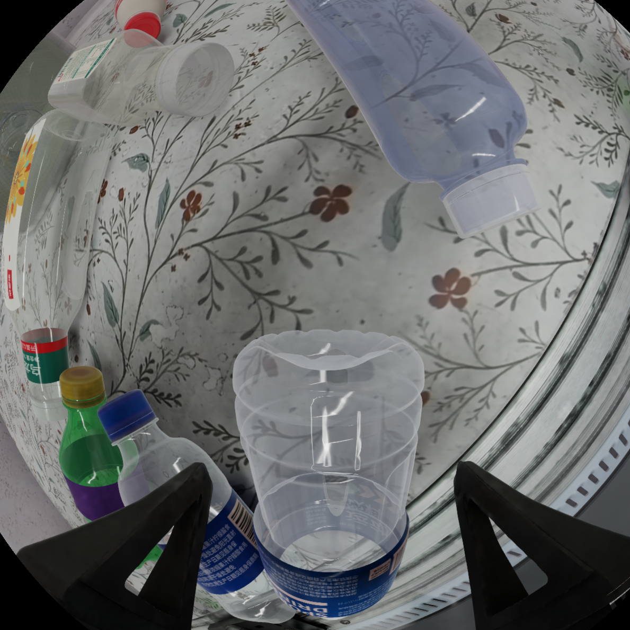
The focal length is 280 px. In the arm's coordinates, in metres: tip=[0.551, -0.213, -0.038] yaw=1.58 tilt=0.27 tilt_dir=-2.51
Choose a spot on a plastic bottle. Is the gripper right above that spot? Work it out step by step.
Plastic bottle: at (35, 292)
Going straight down, the gripper lands at: (343, 442)
Error right in the picture ≈ -0.172 m
Error up in the picture ≈ 0.071 m
Picture right, in the arm's axes = (cos(yaw), sin(yaw)) = (cos(1.58), sin(1.58)) = (-0.009, 1.000)
Picture up, in the arm's axes = (-sin(yaw), cos(yaw)) = (-1.000, -0.009)
Move = error right · picture right + error up · picture up = -0.172 · (-0.009, 1.000) + 0.071 · (-1.000, -0.009) = (-0.069, -0.173) m
New position = tip + move = (0.551, -0.213) + (-0.069, -0.173) = (0.482, -0.386) m
Distance to move = √((-0.069)² + (-0.173)²) = 0.186 m
Lined up (within 0.02 m)? 0.186 ≥ 0.02, so no
